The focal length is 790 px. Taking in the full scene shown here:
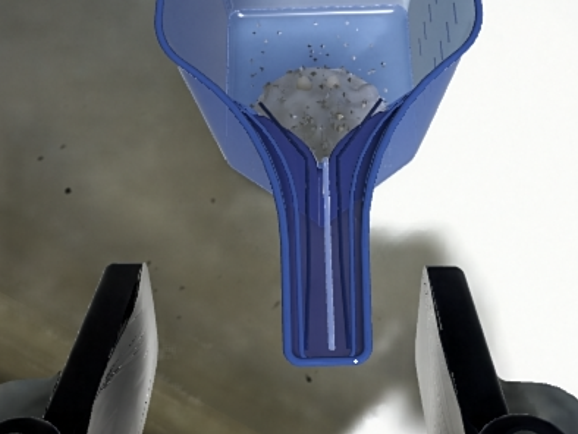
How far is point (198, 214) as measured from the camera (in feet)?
0.703

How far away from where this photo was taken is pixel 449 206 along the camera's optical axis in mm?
212

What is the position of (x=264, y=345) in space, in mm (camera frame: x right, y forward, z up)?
(-6, 204, -33)

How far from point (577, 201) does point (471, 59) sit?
51 millimetres

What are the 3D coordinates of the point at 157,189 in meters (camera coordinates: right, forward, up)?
(-0.036, 0.217, 0.007)

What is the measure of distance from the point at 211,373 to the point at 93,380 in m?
0.100

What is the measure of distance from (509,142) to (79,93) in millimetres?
123

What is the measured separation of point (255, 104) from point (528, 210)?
0.265 ft

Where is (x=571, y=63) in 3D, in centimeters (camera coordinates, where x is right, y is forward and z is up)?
(8.2, 22.5, 4.4)

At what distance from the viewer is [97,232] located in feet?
0.704

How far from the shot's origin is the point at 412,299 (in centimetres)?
20.4

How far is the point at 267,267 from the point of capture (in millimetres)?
209

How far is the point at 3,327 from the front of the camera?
0.225m

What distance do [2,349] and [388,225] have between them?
0.116 m

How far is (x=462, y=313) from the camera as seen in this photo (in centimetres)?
11.9

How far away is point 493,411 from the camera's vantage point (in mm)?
101

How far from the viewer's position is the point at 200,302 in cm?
20.8

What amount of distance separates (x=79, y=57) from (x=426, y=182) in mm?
107
